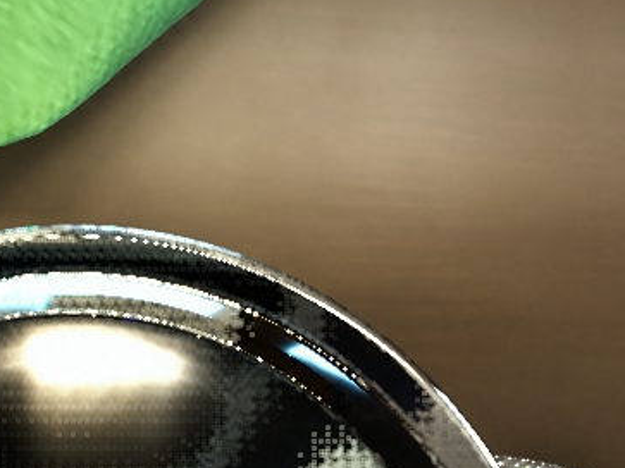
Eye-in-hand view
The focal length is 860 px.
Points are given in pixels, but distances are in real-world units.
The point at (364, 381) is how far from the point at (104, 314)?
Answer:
2.7 cm
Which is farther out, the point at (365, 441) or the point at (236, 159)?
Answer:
the point at (236, 159)
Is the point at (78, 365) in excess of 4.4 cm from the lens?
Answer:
yes
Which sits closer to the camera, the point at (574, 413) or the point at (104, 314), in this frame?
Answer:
the point at (104, 314)
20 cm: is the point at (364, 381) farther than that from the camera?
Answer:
no
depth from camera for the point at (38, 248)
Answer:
8.4 cm
